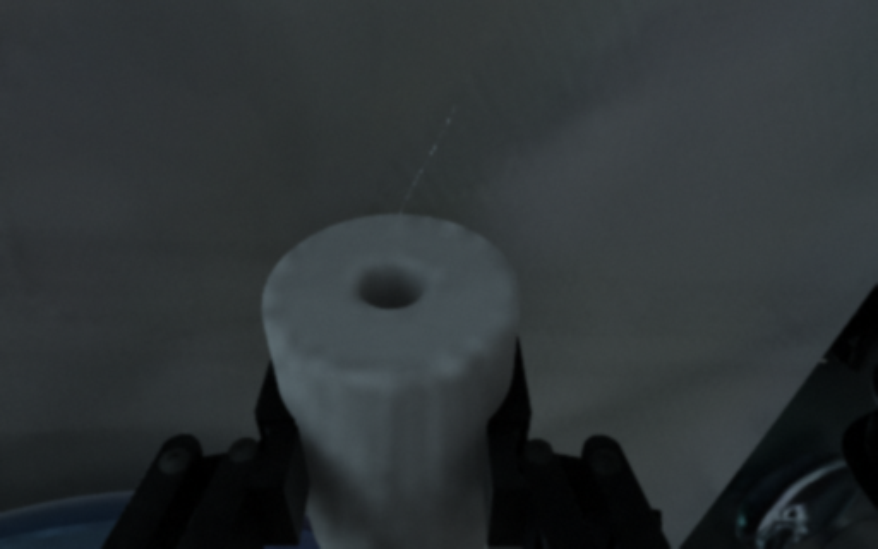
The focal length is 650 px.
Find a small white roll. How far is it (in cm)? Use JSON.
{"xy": [400, 414], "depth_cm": 9.1}
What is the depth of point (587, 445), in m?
0.101
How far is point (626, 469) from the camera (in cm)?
9.7
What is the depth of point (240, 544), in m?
0.094
